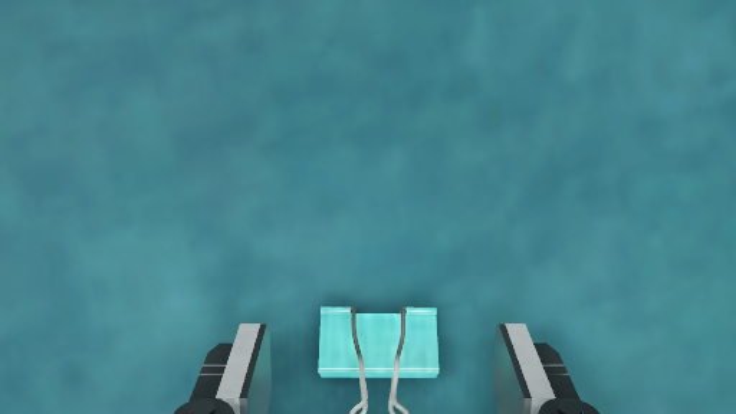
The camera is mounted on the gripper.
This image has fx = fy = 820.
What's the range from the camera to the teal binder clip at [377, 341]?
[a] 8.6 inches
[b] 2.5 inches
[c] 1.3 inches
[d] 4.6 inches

[a]

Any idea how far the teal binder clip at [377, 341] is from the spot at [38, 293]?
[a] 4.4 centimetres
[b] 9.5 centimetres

[b]

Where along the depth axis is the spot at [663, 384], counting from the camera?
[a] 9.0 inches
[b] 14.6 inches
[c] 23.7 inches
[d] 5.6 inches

[a]

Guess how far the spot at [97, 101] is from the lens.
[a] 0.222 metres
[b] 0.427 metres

[a]

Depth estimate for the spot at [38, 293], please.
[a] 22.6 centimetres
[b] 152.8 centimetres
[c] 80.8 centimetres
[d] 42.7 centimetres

[a]

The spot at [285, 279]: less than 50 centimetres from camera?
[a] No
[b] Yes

[b]

